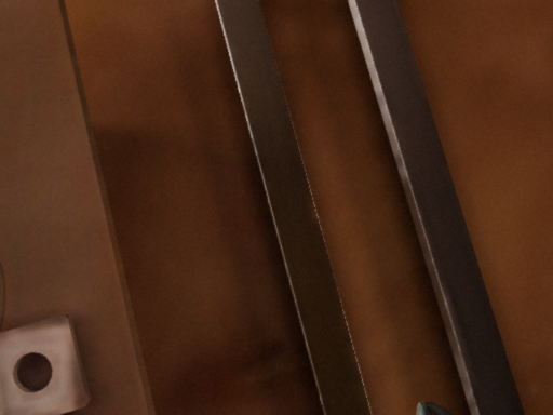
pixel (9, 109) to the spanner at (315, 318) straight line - 18 cm.
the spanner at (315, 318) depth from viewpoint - 28 cm.
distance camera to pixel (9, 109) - 19 cm.
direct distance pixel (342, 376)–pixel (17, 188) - 19 cm.
